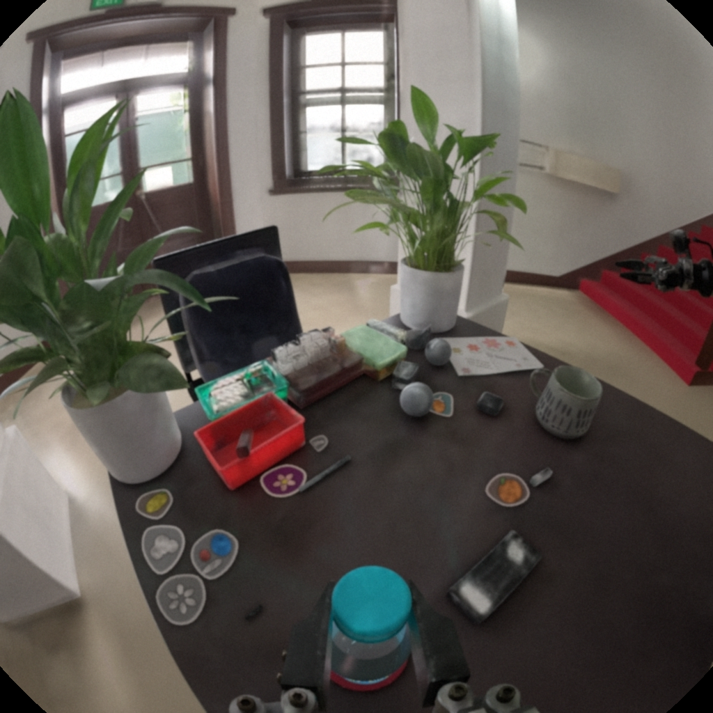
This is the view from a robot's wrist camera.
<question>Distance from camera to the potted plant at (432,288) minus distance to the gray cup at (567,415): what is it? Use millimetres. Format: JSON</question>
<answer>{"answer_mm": 268}</answer>
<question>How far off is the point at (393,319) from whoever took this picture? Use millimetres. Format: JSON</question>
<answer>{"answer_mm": 850}</answer>
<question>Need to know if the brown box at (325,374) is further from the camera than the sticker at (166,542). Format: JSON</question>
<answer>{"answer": true}</answer>
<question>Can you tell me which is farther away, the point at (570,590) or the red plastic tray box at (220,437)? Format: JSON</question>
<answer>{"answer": "red plastic tray box at (220,437)"}</answer>
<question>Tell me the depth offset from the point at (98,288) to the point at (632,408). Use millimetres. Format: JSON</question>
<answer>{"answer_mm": 316}</answer>
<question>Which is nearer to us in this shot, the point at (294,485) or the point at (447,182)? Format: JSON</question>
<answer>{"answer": "point at (294,485)"}</answer>
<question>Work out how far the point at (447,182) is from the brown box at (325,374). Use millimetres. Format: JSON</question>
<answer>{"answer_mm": 525}</answer>
